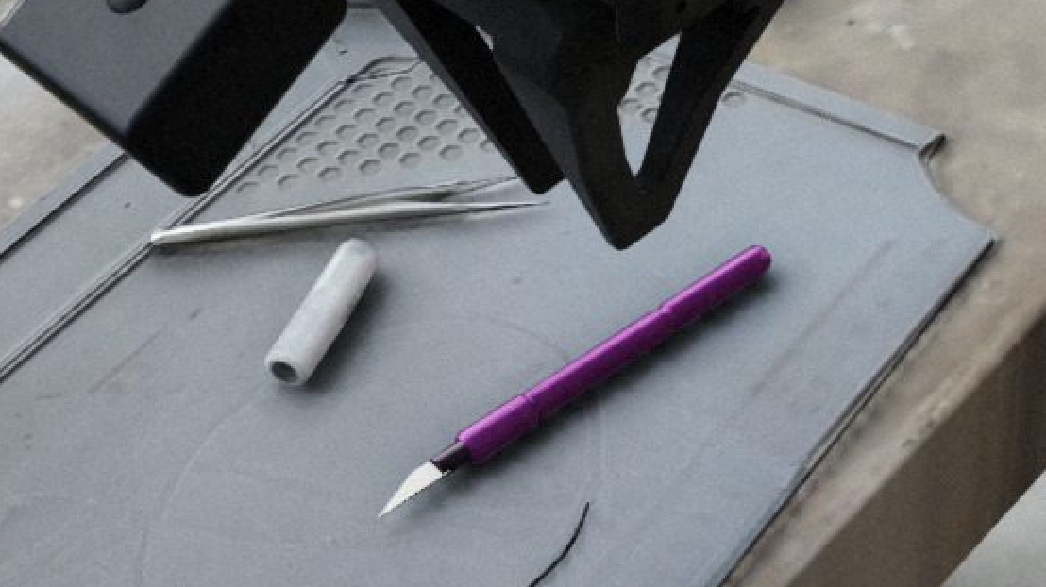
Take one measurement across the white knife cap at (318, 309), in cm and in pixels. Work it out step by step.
True size ≈ 1.1 cm
Edge pixels: (305, 300), (343, 325)
Apparent size = √((343 - 305)² + (325 - 300)²) = 45 px
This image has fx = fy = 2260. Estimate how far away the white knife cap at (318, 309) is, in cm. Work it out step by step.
Depth = focal length · true size / apparent size = 2260 · 1.1 / 45 = 55.2 cm
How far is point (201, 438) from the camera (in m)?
0.542
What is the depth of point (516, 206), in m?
0.586
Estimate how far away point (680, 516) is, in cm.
50.8
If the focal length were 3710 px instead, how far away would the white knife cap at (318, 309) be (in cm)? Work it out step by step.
Depth = focal length · true size / apparent size = 3710 · 1.1 / 45 = 90.7 cm
